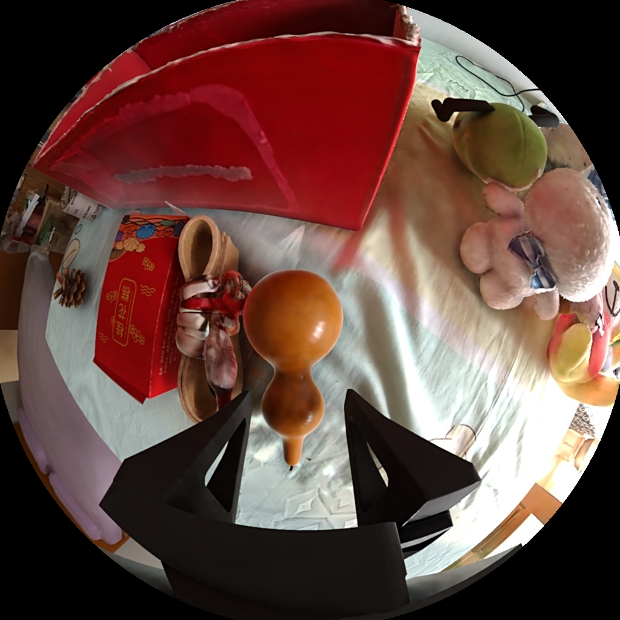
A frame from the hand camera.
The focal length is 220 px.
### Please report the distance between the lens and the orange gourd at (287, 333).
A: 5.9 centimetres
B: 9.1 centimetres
B: 9.1 centimetres

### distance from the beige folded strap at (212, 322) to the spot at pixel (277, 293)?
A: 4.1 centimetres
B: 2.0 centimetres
A: 4.1 centimetres

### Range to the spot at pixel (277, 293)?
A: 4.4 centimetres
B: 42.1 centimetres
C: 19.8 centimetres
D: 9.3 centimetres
D: 9.3 centimetres

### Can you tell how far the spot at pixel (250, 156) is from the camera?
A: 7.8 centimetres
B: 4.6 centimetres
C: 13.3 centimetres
A: 7.8 centimetres

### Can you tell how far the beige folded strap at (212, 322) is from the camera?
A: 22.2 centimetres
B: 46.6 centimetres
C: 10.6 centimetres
C: 10.6 centimetres

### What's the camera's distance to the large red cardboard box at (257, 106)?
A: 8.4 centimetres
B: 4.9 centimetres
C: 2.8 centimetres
B: 4.9 centimetres

